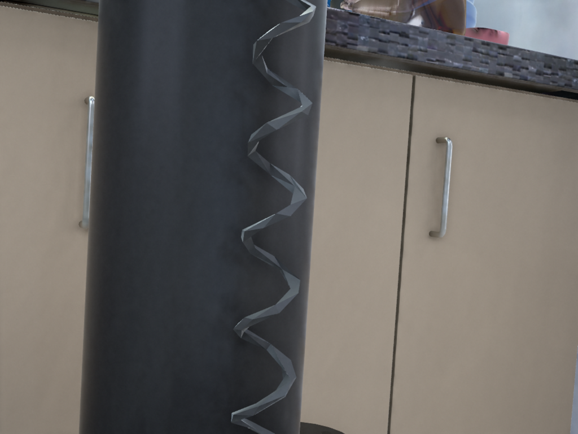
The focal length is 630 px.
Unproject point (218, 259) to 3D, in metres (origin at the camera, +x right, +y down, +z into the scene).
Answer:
(-0.046, 0.027, 0.406)

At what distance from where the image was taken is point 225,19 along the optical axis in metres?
0.40

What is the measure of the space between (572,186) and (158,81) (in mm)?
887

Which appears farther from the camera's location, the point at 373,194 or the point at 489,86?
the point at 489,86

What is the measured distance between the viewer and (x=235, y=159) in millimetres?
406

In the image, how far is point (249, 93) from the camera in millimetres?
406

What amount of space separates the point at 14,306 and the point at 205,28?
1.466ft

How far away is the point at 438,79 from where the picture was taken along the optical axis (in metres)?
0.94

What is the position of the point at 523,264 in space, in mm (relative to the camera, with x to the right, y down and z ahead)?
(387, 78, 1043)

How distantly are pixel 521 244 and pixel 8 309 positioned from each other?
2.532 feet

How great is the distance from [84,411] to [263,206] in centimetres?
19.5

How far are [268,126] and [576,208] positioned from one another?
0.89 metres

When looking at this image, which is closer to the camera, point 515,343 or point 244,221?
point 244,221

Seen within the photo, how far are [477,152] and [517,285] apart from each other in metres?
0.24

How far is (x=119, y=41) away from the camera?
0.41 metres

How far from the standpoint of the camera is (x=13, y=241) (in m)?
0.69

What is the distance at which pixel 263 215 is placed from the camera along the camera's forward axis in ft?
1.37

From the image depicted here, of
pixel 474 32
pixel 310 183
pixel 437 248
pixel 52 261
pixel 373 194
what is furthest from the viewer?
pixel 474 32

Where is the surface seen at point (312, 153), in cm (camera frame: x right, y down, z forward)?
(1.7, -4.6, 45.8)

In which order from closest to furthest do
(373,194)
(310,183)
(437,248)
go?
1. (310,183)
2. (373,194)
3. (437,248)

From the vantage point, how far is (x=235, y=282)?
411 millimetres

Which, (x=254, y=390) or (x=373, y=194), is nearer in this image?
(x=254, y=390)

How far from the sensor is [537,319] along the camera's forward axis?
1.07m
